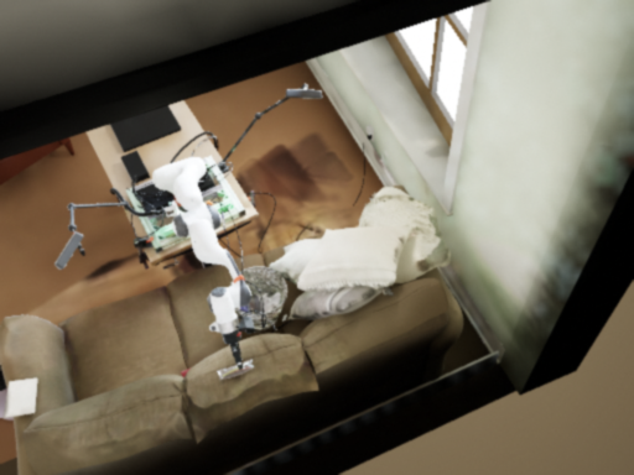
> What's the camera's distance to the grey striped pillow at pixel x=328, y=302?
2.97m
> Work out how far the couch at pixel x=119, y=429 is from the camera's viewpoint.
2.65m
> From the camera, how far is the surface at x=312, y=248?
3.30m
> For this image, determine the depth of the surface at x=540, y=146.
2.53m
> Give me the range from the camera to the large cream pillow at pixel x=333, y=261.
2.98m
